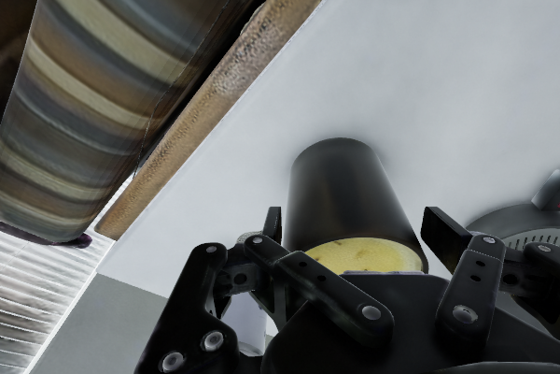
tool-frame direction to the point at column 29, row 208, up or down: down
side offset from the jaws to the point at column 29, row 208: 37 centimetres left
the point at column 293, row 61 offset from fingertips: 4 centimetres left, 9 centimetres up and 4 centimetres forward
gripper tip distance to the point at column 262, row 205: 11 centimetres
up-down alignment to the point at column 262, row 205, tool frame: 3 centimetres down
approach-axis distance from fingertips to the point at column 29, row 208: 14 centimetres
